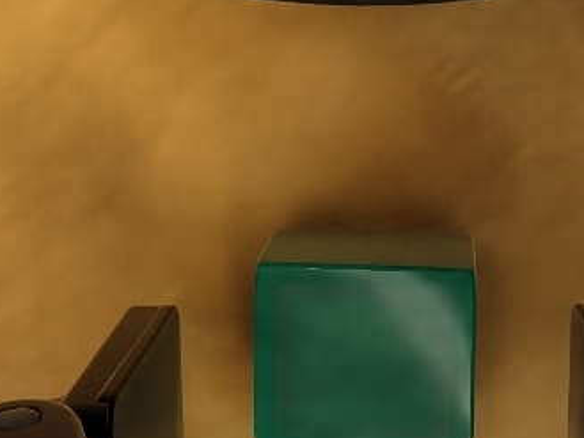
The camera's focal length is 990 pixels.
Seen from the camera, the green block at (391, 302) lies at a depth of 5.9 inches.
The surface at (178, 123) lies at roughly 6.7 inches from the camera.
The camera's distance to the surface at (7, 375) comes out to 7.2 inches.
